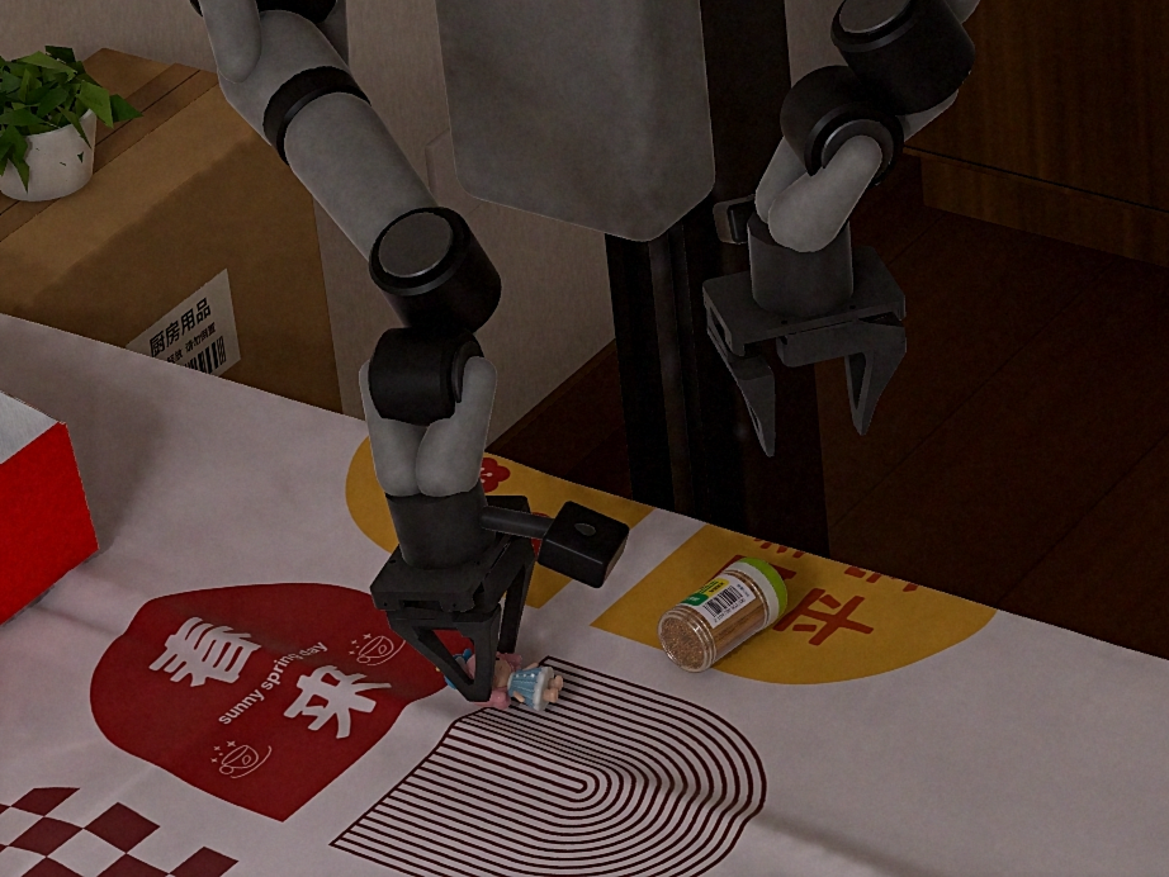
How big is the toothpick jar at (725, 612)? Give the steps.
True size ≈ 6.9 cm
Edges: (667, 654), (760, 588)
Apparent size = √((760 − 667)² + (654 − 588)²) = 114 px
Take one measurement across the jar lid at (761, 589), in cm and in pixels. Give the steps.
True size ≈ 4.1 cm
Edges: (741, 559), (780, 615)
Apparent size = √((780 − 741)² + (615 − 559)²) = 68 px
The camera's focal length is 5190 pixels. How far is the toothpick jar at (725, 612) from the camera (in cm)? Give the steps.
Distance = focal length × true size ÷ apparent size = 5190 × 6.9 ÷ 114 = 314.1 cm
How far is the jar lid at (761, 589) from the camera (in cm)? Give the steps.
Distance = focal length × true size ÷ apparent size = 5190 × 4.1 ÷ 68 = 312.9 cm
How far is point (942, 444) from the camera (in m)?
4.684
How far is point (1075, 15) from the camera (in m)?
4.743
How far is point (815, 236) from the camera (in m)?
2.862
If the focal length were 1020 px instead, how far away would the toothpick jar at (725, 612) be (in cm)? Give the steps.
Distance = focal length × true size ÷ apparent size = 1020 × 6.9 ÷ 114 = 61.7 cm
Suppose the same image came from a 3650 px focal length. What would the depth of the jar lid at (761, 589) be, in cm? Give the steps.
Distance = focal length × true size ÷ apparent size = 3650 × 4.1 ÷ 68 = 220.1 cm
